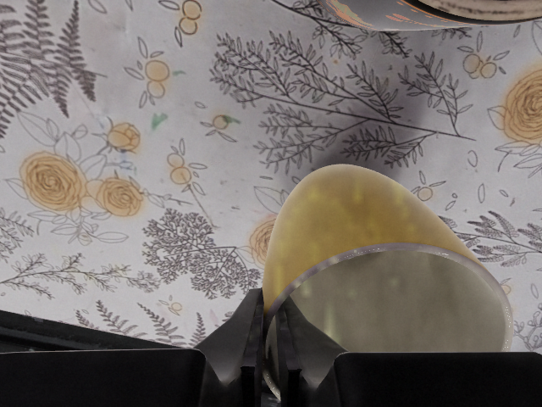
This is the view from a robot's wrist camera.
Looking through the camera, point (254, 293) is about 5.3 inches away.
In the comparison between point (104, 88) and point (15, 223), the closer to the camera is point (104, 88).
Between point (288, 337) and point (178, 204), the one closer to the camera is point (288, 337).
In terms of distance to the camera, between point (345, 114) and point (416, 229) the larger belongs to point (345, 114).
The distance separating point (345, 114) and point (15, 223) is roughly 8.7 inches.
